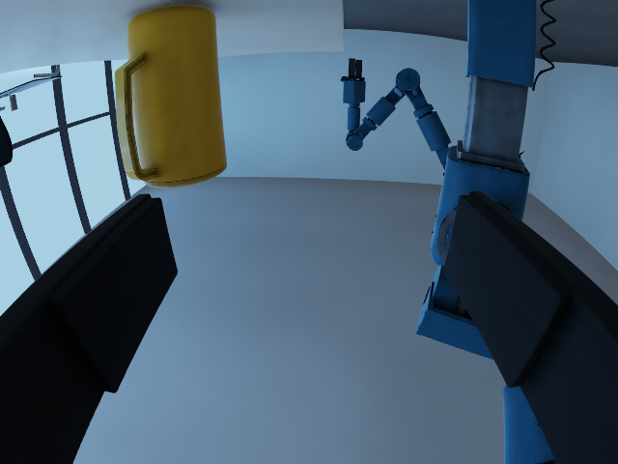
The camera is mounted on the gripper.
Input: How much do the fingers need to go left or right to get in line with the yellow jug near x=189, y=141?
Output: Left by 16.5 cm.
Input: Tell me the up/down offset of the spot at pixel x=174, y=1 relative to the end effector's line of sight in the wrist image.
Output: Up by 15.8 cm.
Input: Tell me the sideways distance I'd have to cover to line up with the spot at pixel x=174, y=1.
Output: Left by 17.5 cm.
Input: how far do the fingers have to go forward to get to the yellow jug near x=189, y=141
Output: About 35.5 cm.
